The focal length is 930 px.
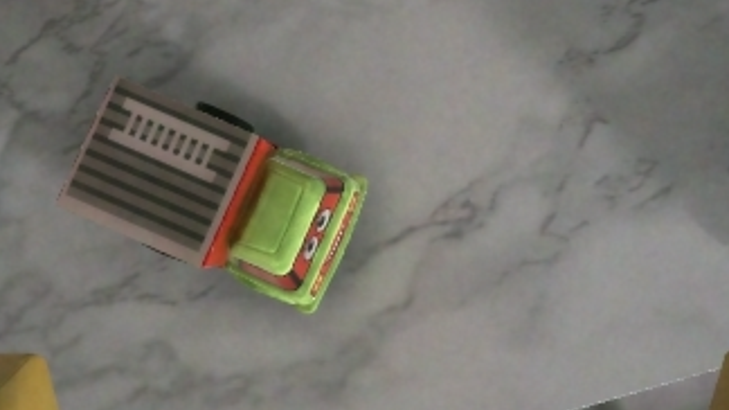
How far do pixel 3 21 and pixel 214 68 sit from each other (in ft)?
0.158

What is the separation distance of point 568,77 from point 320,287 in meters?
0.070

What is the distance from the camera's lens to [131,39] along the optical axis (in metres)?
0.205

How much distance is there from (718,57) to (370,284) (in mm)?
90

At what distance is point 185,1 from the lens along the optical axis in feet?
0.673

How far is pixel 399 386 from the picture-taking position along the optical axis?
0.648 feet

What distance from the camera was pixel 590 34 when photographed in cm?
20.0

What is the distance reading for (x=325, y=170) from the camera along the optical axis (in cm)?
18.5

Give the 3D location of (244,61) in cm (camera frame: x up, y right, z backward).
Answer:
(3.1, -2.6, -20.4)

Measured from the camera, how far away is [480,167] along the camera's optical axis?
19.9cm

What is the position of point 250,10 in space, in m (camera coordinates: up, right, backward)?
(0.043, -0.025, -0.204)

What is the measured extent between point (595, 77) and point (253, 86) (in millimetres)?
74

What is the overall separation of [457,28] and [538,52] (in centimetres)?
1.8

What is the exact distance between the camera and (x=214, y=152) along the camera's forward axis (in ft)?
0.544

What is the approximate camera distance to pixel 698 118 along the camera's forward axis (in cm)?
19.7

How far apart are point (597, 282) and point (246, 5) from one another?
97 mm

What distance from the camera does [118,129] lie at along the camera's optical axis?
0.167 m

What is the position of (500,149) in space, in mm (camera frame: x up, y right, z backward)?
(12, 29, -199)
